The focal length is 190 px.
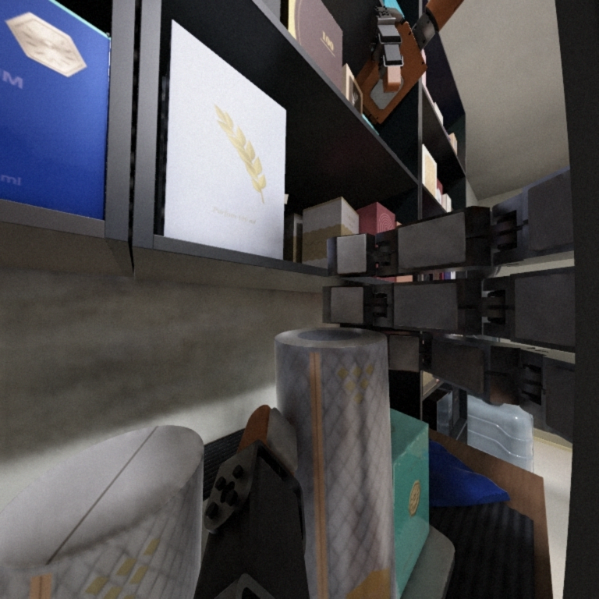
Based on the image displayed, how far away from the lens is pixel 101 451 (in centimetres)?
12.4

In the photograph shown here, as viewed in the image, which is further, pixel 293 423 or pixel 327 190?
pixel 327 190

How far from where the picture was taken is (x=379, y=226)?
40.2cm

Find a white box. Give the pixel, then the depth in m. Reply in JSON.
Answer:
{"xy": [232, 211], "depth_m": 0.208}

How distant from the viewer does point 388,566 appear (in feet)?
0.387

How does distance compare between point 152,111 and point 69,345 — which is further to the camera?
point 69,345

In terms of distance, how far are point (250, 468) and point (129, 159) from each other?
0.203 meters

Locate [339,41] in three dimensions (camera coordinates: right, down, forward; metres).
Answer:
(0.073, -0.467, 0.349)

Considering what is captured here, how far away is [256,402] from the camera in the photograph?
0.482 meters

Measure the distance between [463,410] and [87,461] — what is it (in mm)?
1194

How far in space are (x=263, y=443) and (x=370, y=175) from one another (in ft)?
1.813

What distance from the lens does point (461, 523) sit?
262 mm

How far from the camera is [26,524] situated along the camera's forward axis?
8.3 centimetres

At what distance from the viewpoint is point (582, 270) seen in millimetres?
12

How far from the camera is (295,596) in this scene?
2.16 inches

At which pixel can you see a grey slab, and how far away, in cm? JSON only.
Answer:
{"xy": [438, 554], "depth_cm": 21.3}

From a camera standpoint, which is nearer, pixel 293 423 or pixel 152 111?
pixel 293 423

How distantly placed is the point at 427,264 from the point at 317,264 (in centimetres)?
28.0

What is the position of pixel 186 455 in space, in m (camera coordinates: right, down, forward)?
(-0.071, 0.099, 0.121)
